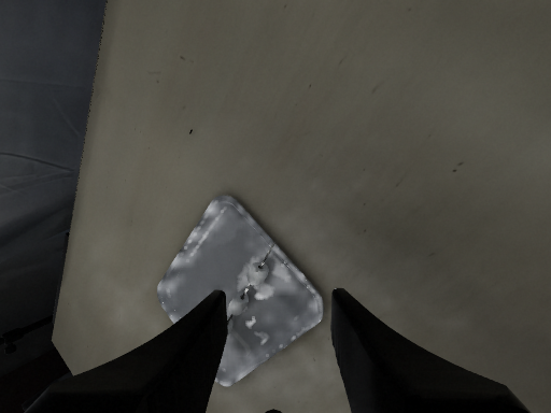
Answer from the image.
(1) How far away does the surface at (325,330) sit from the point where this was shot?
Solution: about 30.3 cm
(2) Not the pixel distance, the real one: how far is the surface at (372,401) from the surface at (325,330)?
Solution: about 25.8 cm
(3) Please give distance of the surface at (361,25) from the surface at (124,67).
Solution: about 34.5 cm
